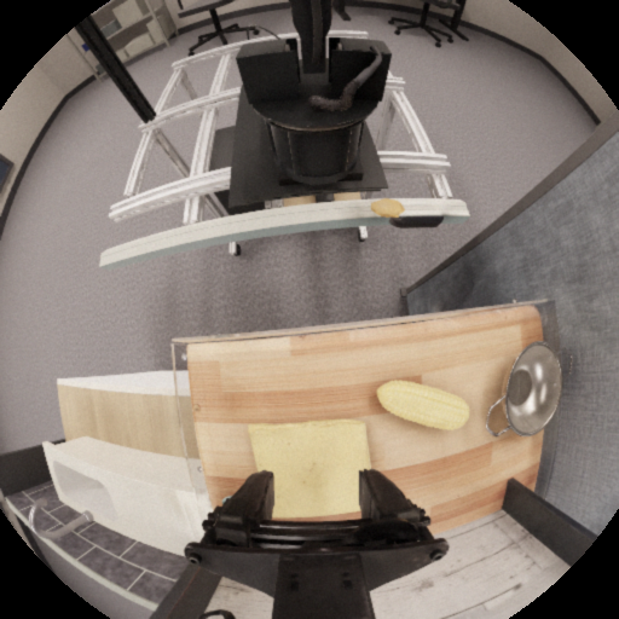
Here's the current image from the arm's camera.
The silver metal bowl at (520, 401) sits 19.8 cm from the camera.
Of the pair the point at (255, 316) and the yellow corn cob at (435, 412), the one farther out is the point at (255, 316).
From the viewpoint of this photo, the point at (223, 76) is 32.5 cm away.
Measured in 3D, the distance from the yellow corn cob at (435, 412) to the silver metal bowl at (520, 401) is 13.4 cm.
